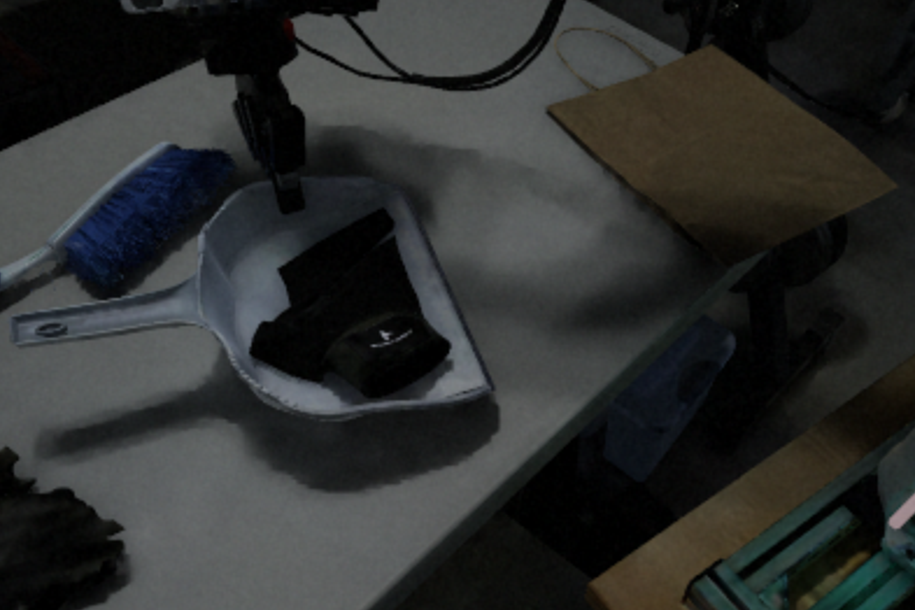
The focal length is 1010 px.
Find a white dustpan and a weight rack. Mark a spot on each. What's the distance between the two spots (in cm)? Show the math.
White dustpan: at (238, 275), depth ≈ 85.1 cm
Weight rack: at (767, 308), depth ≈ 183.2 cm
Offset in the image plane ≈ 64.0 cm
Depth offset = 183.2 - 85.1 = 98.1 cm
Straight-line distance = √(offset in the image plane² + depth offset²) = √(64.0² + 98.1²) = 117.1 cm
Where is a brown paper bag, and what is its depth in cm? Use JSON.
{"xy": [746, 192], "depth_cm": 104.7}
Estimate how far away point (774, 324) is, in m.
1.851
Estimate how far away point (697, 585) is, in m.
0.865
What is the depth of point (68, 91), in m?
2.372
